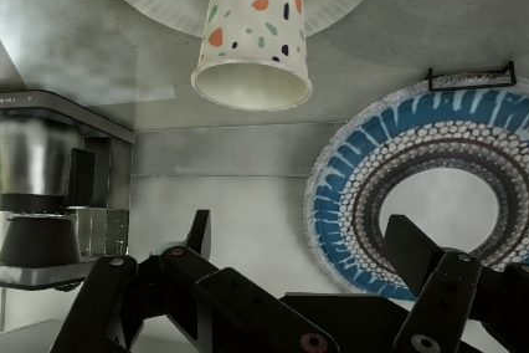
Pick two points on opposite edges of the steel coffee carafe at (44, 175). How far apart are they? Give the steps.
Actual size: about 17.8 cm
Opposite edges: (44, 118), (44, 215)
Size in pixels = 215 - 118 = 97 px
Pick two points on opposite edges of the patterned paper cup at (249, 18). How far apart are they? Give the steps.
Actual size: about 6.7 cm
Opposite edges: (206, 18), (304, 18)
Size in pixels = 304 - 206 = 98 px
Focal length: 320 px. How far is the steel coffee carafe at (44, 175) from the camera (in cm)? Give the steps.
Depth = focal length * actual size / size in pixels = 320 * 17.8 / 97 = 58.7 cm
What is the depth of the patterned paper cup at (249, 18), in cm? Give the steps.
Depth = focal length * actual size / size in pixels = 320 * 6.7 / 98 = 21.9 cm
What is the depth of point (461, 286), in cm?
9.1
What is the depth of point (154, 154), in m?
0.774
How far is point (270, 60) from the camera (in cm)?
19.4
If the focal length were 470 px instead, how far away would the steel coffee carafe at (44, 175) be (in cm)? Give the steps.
Depth = focal length * actual size / size in pixels = 470 * 17.8 / 97 = 86.2 cm
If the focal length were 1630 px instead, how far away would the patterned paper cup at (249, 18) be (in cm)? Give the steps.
Depth = focal length * actual size / size in pixels = 1630 * 6.7 / 98 = 111.4 cm
